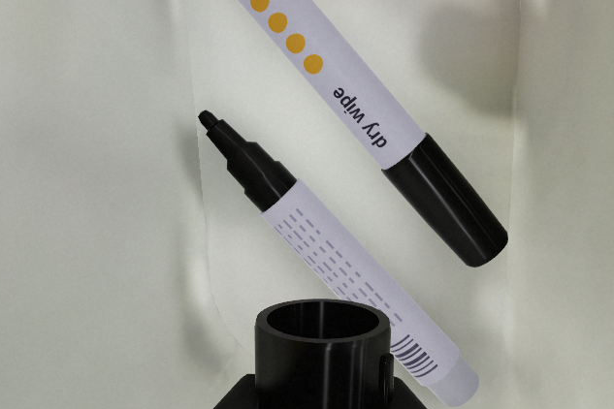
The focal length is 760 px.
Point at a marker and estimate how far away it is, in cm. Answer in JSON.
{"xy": [336, 250], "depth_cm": 22.7}
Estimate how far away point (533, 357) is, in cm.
20.8
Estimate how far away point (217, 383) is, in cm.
22.8
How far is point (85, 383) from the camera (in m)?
0.176
